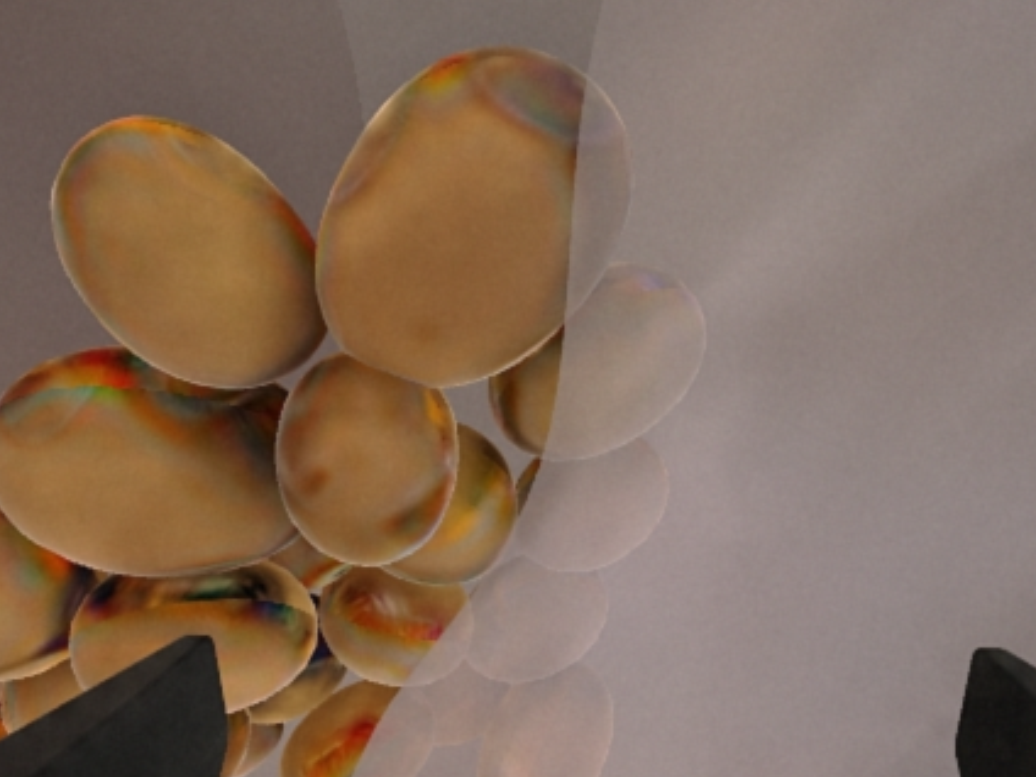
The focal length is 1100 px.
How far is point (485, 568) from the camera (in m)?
0.281
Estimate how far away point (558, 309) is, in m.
0.217
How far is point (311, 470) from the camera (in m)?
0.229
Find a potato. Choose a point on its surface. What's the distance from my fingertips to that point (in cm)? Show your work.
Where the fingertips would meet: at (589, 688), depth ~ 11.5 cm
Potato: at (208, 238), depth ~ 21.0 cm
Forward = object depth - fingertip depth = 21.0 - 11.5 = 9.5 cm
Right of the fingertips ~ -7.1 cm
Down from the fingertips ~ -6.0 cm
Straight-line distance = sqrt(forward**2 + right**2 + down**2) = sqrt(9.5**2 + (-7.1)**2 + (-6.0)**2) = 13.3 cm
